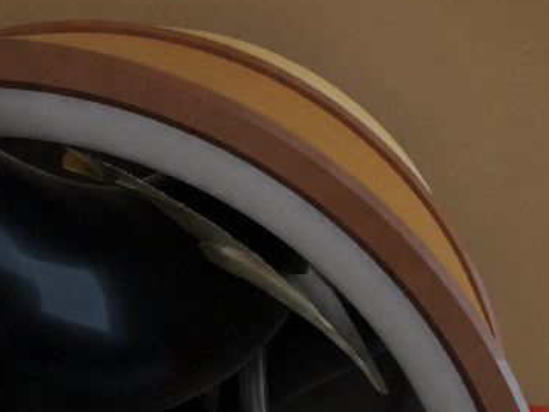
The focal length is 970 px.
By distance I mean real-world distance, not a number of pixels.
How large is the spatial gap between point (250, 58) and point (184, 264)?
40 mm

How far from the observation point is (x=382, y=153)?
12.3cm

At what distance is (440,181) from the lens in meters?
0.204

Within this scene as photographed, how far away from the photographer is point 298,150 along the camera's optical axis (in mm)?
84

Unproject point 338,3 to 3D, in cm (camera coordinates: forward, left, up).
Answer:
(20.1, -1.3, 4.3)

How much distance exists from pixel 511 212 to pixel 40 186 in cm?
14.3

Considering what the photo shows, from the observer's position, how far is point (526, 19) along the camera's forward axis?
0.201m

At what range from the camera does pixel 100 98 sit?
3.32 inches

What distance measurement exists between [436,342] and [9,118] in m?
0.043

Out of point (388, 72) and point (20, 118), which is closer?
point (20, 118)

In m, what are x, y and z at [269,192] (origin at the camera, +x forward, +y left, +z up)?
(0.085, 0.000, 0.001)

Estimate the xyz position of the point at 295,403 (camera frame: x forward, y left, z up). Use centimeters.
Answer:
(16.9, -0.4, -3.4)

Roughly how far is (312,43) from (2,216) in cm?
13.5

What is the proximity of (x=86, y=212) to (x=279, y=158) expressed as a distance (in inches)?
0.66

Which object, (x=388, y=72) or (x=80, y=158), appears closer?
(x=80, y=158)

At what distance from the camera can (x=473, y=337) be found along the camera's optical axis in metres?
0.085

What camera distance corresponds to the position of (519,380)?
0.680 feet

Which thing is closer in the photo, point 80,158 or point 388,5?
point 80,158

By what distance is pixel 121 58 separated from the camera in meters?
0.084

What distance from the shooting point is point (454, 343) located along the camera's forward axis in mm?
86
